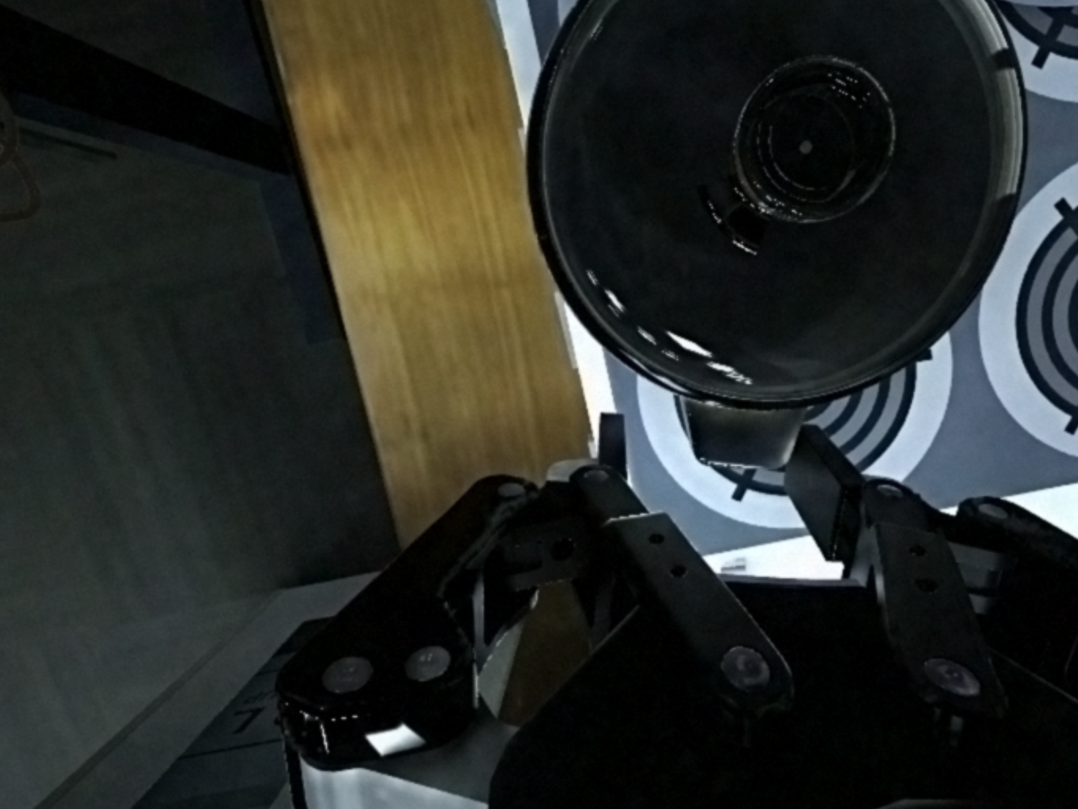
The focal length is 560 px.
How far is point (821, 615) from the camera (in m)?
0.09
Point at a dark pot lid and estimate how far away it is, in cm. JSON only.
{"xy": [731, 147], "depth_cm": 12.2}
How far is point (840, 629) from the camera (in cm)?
8.3
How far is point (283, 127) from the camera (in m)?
0.91
